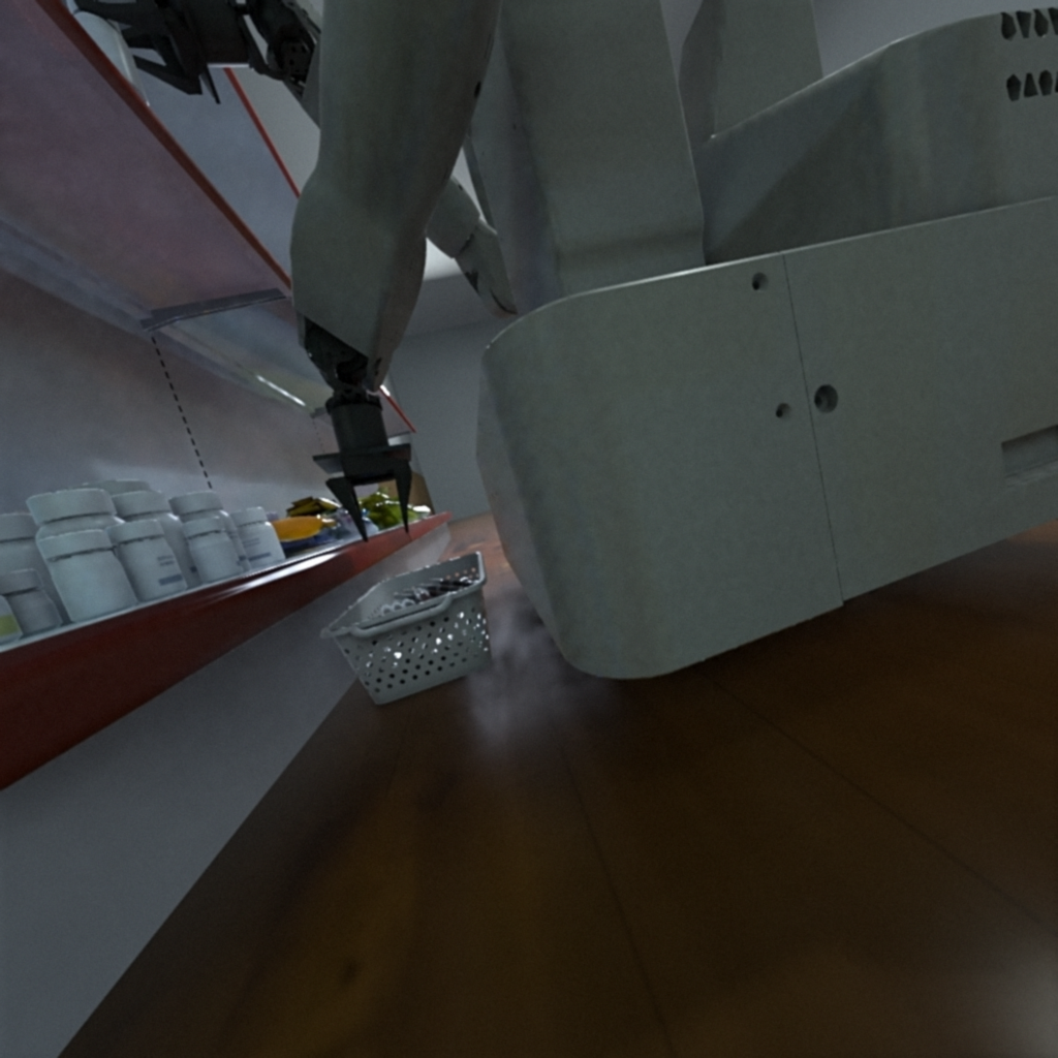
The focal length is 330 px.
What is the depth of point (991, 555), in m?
0.32
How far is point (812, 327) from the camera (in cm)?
17.0
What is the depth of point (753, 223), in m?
0.29
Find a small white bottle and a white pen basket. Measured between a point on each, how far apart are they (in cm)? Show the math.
Small white bottle: pixel (88, 576), depth ~ 22.4 cm
White pen basket: pixel (361, 632), depth ~ 32.0 cm
Difference across the image ~ 15.0 cm
Depth difference = 32.0 - 22.4 = 9.6 cm
Total distance = sqrt(difference across the image**2 + depth difference**2) = sqrt(15.0**2 + 9.6**2) = 17.8 cm
